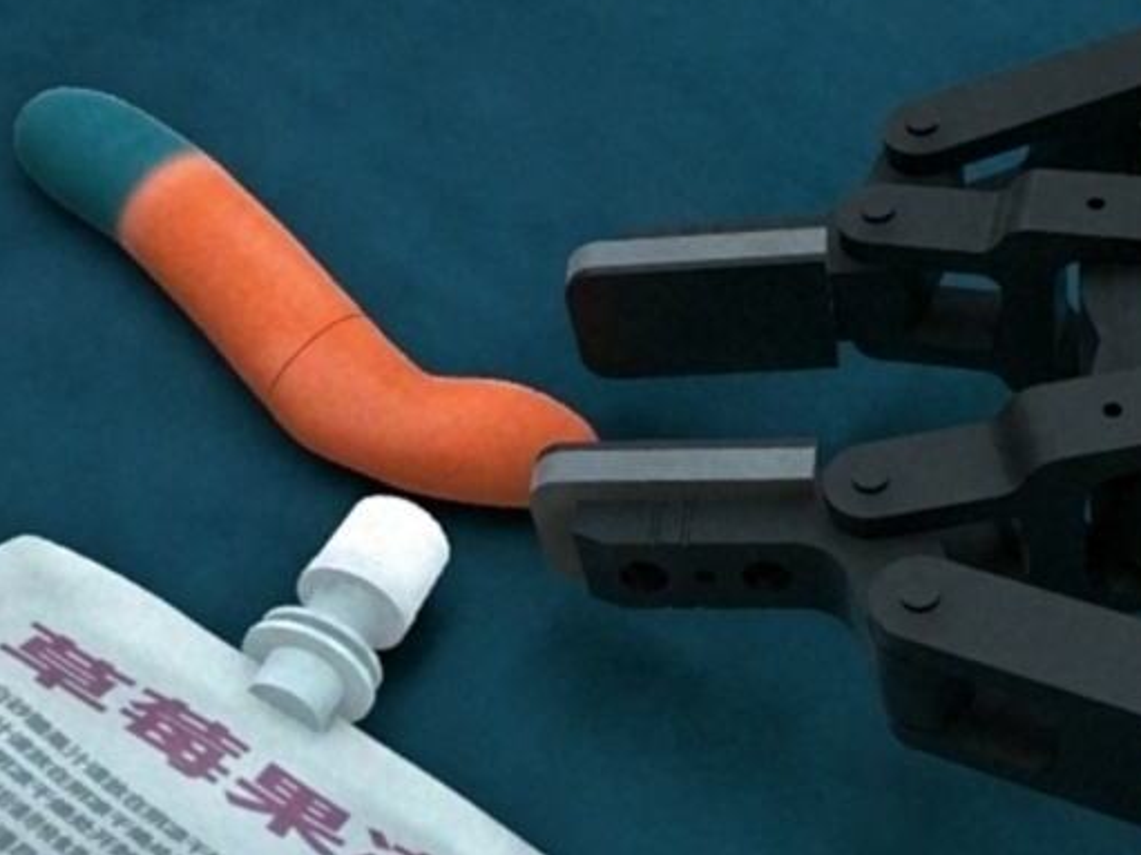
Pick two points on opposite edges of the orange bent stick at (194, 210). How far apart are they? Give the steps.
True size ≈ 1.8 cm
Endpoints: (142, 265), (229, 175)
Apparent size = √((229 - 142)² + (265 - 175)²) = 125 px
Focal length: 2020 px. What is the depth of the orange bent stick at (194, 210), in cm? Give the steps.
Depth = focal length · true size / apparent size = 2020 · 1.8 / 125 = 29.1 cm
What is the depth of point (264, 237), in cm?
28.9
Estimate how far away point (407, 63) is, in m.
0.35
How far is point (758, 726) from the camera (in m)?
0.29
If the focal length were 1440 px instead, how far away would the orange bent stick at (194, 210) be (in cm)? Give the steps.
Depth = focal length · true size / apparent size = 1440 · 1.8 / 125 = 20.7 cm
